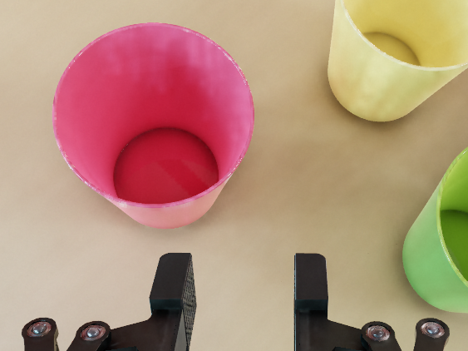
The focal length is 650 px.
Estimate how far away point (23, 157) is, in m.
0.32
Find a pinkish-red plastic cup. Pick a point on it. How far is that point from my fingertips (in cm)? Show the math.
Where the fingertips would meet: pixel (243, 286), depth: about 16.8 cm
Pinkish-red plastic cup: pixel (188, 136), depth: about 32.6 cm
Ahead = object depth - fingertip depth = 32.6 - 16.8 = 15.8 cm
Right of the fingertips: about -3.8 cm
Down from the fingertips: about -5.7 cm
Straight-line distance = sqrt(ahead^2 + right^2 + down^2) = sqrt(15.8^2 + (-3.8)^2 + (-5.7)^2) = 17.2 cm
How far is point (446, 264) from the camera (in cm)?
24.8
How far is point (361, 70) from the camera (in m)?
0.29
